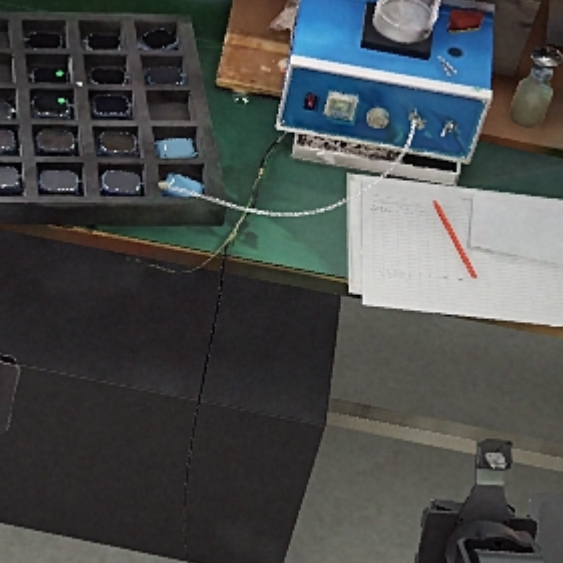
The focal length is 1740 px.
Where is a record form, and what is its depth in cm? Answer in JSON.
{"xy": [403, 243], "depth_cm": 207.7}
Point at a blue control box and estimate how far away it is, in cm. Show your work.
Pixel: (447, 129)
Opposite edges: (288, 50), (490, 85)
Size in the image = sqrt((490 - 288)**2 + (85 - 50)**2) = 205 px
True size ~ 24.3 cm
Distance = focal length * true size / size in the image = 1740 * 24.3 / 205 = 206.3 cm
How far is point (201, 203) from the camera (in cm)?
204.9
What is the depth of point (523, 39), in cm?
223.6
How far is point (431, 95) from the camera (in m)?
2.072
